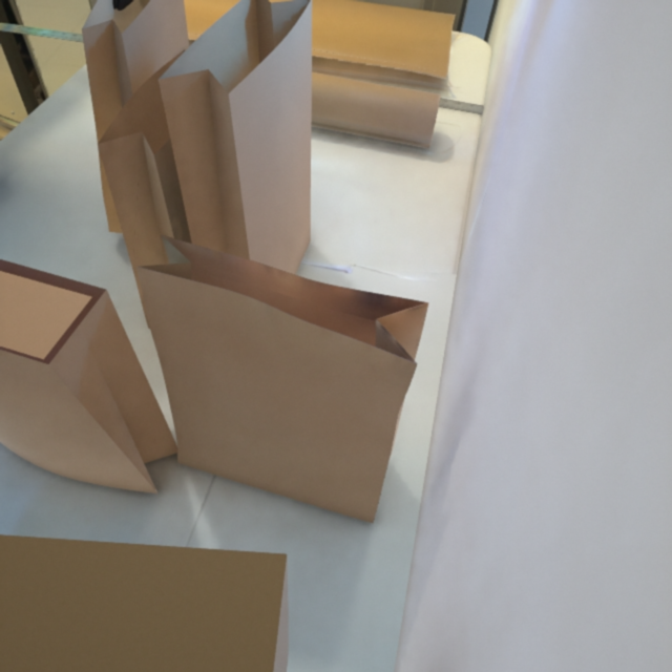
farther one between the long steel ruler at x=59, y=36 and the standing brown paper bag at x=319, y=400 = the long steel ruler
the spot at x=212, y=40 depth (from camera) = 20.2 inches
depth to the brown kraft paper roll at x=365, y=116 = 37.0 inches
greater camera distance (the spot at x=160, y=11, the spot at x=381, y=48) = the spot at x=381, y=48
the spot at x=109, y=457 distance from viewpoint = 19.6 inches
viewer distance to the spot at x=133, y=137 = 20.2 inches
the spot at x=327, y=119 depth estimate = 37.8 inches
